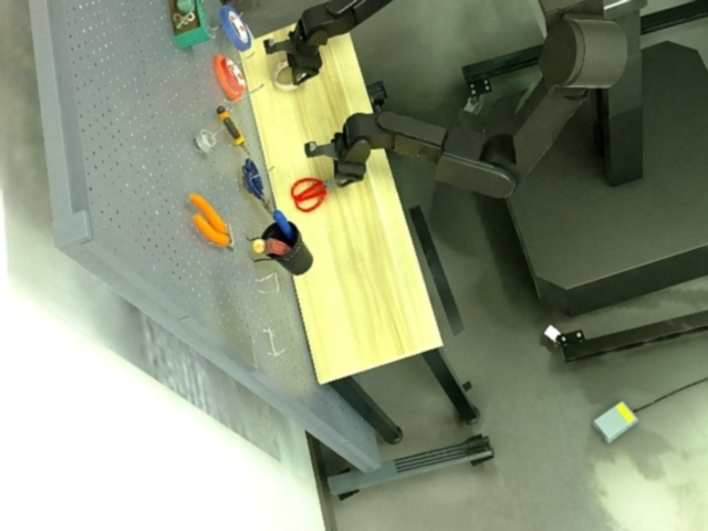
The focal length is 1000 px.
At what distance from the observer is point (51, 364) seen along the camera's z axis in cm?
141.0

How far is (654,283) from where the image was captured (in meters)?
2.614

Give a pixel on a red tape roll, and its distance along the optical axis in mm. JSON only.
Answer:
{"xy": [242, 83], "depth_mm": 2335}

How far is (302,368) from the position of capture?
2104 millimetres

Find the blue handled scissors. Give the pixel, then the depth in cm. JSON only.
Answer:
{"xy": [258, 193], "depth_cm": 209.0}

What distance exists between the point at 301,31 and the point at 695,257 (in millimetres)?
1132

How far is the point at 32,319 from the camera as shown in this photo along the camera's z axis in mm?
1398

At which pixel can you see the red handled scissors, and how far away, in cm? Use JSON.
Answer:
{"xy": [300, 197], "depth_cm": 235.2}

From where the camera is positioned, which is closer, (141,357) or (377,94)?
(141,357)

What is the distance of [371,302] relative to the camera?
2.203 m

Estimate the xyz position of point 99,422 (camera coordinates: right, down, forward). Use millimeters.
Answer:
(-384, 236, 1500)

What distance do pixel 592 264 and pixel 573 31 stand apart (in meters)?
0.897

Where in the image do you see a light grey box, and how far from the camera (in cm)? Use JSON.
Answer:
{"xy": [608, 426], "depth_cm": 256.3}

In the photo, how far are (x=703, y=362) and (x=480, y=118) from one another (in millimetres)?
988

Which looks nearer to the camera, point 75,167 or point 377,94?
point 75,167

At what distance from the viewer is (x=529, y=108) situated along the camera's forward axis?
75.72 inches

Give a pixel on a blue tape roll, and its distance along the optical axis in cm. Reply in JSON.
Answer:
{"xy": [227, 24], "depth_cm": 229.3}

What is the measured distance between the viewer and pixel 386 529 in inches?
104.05

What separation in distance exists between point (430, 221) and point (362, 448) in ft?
2.709

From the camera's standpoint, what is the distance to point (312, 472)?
2.650 meters

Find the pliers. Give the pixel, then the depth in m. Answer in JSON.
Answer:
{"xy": [214, 220], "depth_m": 1.748}

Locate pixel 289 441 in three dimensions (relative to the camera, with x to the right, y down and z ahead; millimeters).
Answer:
(-164, 446, 2519)

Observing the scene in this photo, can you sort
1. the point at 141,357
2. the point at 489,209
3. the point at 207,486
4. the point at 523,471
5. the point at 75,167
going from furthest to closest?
the point at 489,209 → the point at 523,471 → the point at 207,486 → the point at 141,357 → the point at 75,167
